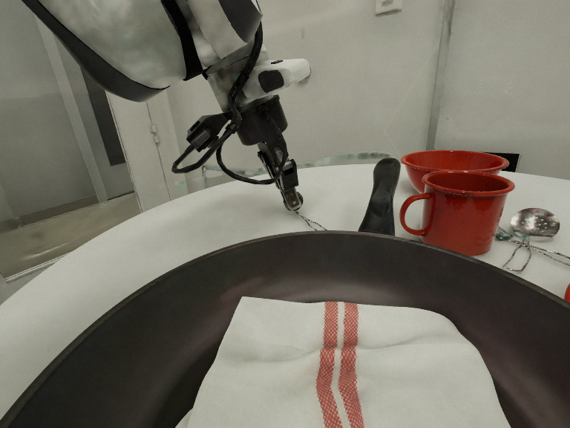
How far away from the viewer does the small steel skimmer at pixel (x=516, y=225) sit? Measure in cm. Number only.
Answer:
36.1
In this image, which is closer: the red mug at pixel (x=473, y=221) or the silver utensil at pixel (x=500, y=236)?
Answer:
red mug
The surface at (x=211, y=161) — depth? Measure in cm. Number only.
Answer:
149.6
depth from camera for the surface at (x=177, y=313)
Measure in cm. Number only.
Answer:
22.5
